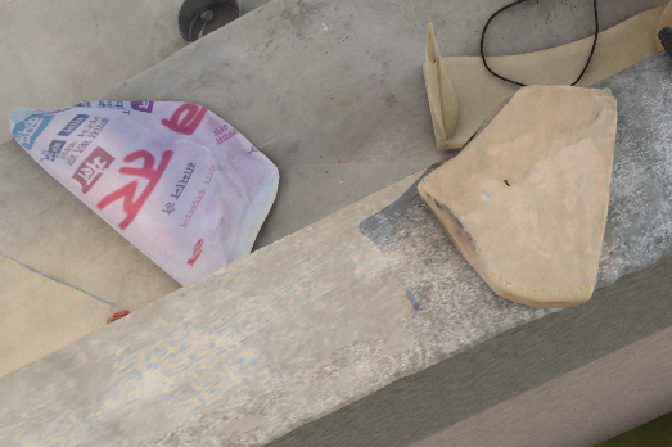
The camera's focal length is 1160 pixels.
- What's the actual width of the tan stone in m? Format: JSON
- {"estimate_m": 0.25}
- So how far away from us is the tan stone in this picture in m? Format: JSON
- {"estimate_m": 1.54}
